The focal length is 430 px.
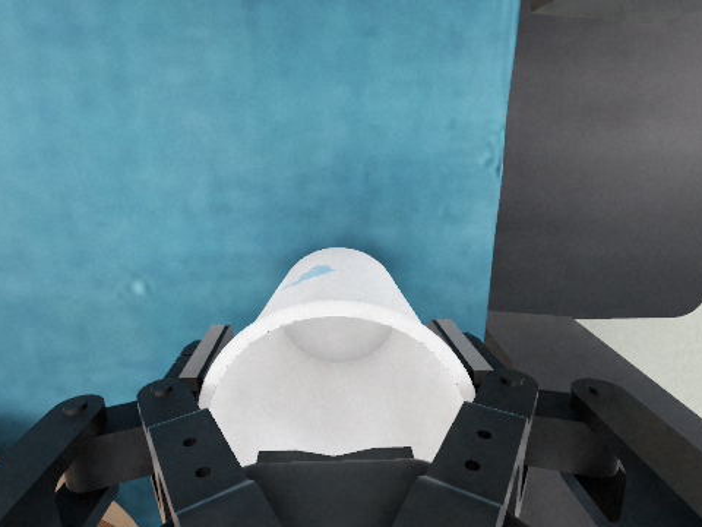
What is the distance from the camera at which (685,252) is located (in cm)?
81.6

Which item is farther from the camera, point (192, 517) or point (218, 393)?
point (218, 393)

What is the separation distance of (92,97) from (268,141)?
0.229 feet

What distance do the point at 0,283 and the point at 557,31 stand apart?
781 mm

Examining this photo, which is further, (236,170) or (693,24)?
(693,24)

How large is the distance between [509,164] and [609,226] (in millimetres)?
216

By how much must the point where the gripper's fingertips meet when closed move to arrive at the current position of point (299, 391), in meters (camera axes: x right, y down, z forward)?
(-0.014, 0.022, 0.018)

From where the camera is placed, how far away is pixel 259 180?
176 mm

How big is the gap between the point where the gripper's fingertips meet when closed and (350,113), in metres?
0.09

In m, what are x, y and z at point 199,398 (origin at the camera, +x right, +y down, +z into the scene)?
(-0.039, 0.035, 0.109)

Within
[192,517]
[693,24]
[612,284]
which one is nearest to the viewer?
[192,517]

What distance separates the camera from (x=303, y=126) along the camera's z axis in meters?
0.17

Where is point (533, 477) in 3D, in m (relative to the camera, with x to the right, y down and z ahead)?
(0.169, 0.201, 0.418)

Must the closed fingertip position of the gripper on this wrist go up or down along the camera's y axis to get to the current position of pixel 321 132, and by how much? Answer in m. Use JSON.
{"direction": "up", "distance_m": 0.082}

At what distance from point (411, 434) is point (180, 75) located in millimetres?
155

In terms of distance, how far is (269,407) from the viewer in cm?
15.1

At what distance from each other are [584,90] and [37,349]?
801 mm

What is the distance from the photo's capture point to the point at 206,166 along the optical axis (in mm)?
172

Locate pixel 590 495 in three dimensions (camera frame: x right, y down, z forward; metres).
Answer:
(0.052, 0.051, 0.099)

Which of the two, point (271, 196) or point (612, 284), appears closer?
point (271, 196)

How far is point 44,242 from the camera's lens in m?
0.18

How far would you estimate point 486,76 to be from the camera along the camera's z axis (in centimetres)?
17.0

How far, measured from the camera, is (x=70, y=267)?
181mm

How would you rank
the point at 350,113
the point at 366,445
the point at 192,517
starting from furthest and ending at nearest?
1. the point at 350,113
2. the point at 366,445
3. the point at 192,517

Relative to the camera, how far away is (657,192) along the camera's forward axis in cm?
77.7

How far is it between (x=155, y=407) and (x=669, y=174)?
0.91 m

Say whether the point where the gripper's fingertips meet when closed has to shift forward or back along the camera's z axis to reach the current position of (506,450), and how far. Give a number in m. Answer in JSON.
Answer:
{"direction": "back", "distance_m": 0.075}
